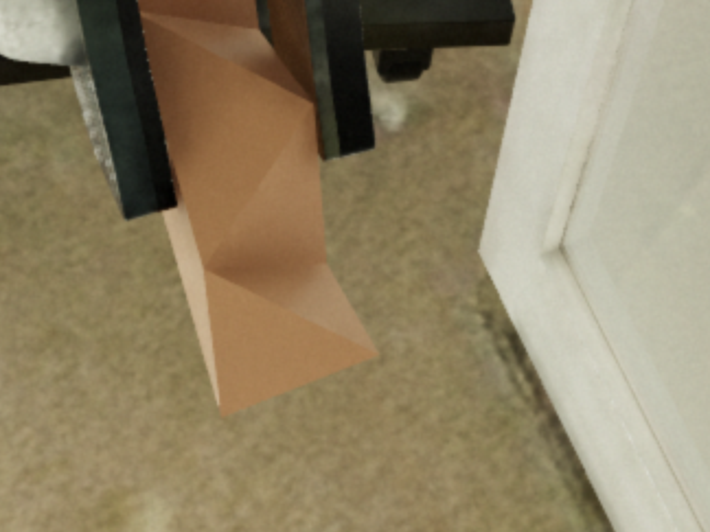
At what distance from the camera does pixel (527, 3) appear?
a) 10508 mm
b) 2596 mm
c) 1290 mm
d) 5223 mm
c)
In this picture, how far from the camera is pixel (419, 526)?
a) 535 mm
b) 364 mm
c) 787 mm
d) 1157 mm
d)
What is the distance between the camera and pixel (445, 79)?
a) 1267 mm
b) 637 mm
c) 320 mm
a)
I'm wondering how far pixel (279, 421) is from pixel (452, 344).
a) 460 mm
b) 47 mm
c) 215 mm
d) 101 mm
d)
